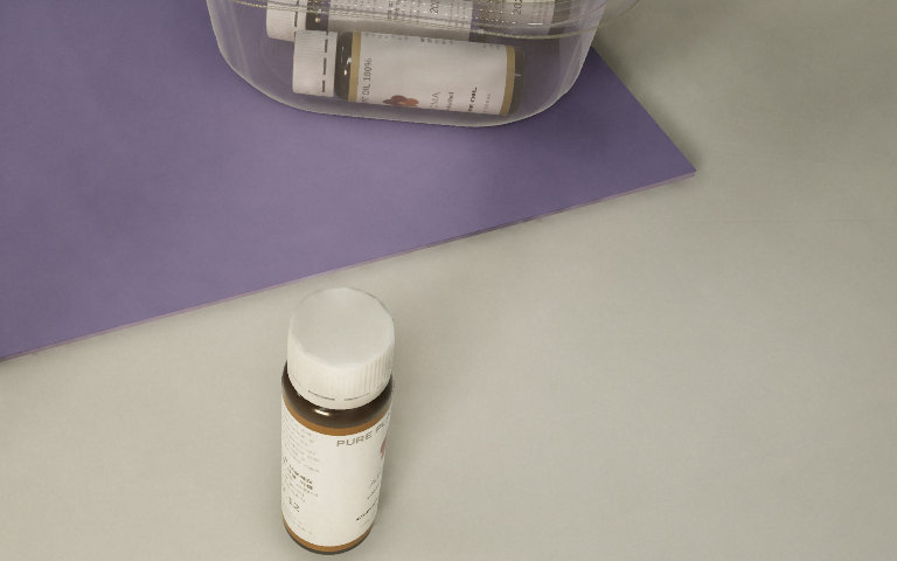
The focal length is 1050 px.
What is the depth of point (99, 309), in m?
0.30
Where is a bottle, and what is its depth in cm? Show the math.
Location: (312, 510)
Edge pixels: (281, 456), (382, 461)
Size in the image = √((382 - 281)² + (461 - 456)²) = 101 px
Actual size ≈ 2.3 cm
Depth = focal length · actual size / size in the image = 1050 · 2.3 / 101 = 23.9 cm
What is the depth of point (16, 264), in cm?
30.4
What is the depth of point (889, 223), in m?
0.37
